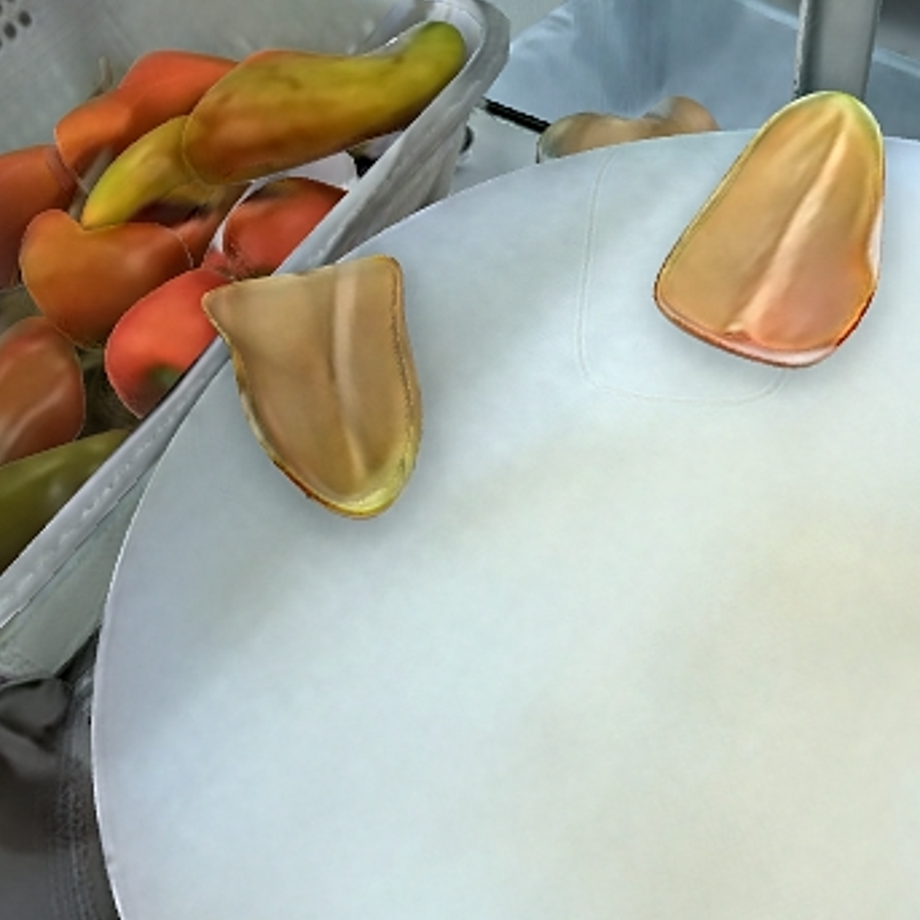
The real width of the tan pepper slice at (363, 430) is roughly 5.3 cm.
Comparing the long yellow pepper at (366, 97) with the tan pepper slice at (363, 430), the nearer to the camera is the tan pepper slice.
